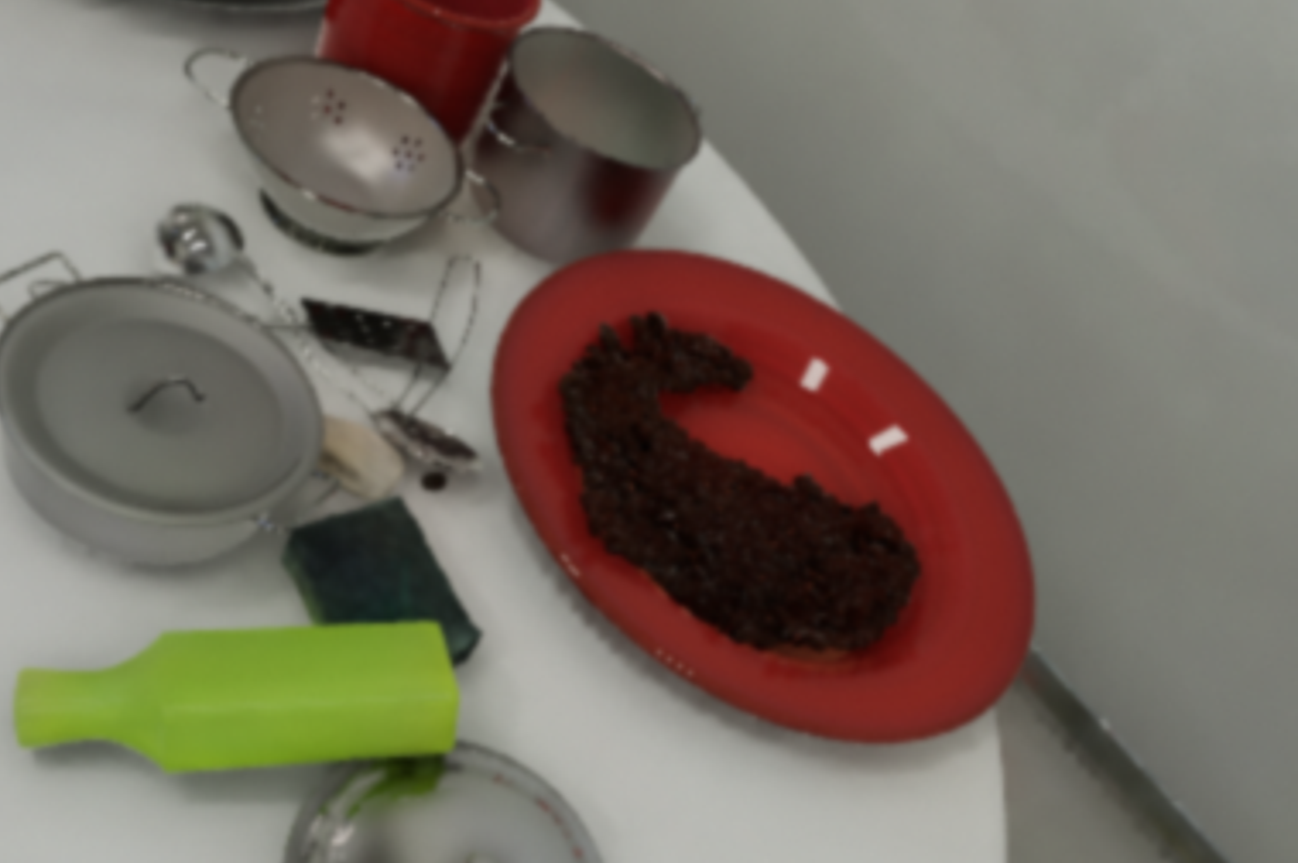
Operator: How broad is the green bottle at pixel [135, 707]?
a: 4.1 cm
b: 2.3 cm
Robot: a
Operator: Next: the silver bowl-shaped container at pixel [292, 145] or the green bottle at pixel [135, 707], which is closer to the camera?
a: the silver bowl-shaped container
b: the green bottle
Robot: b
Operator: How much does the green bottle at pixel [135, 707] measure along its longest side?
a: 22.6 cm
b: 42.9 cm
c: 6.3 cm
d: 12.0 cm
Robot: d
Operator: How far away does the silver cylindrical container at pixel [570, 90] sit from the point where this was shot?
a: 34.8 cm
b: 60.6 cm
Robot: b
